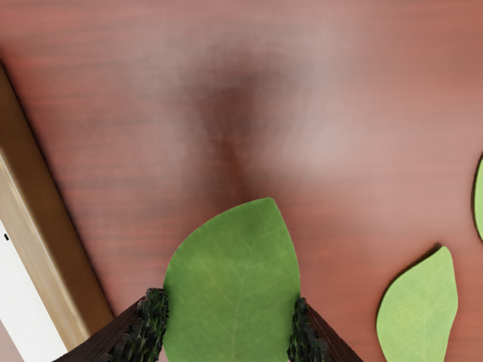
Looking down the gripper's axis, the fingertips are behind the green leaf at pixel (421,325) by 0.051 metres.
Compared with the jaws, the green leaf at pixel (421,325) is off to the right.
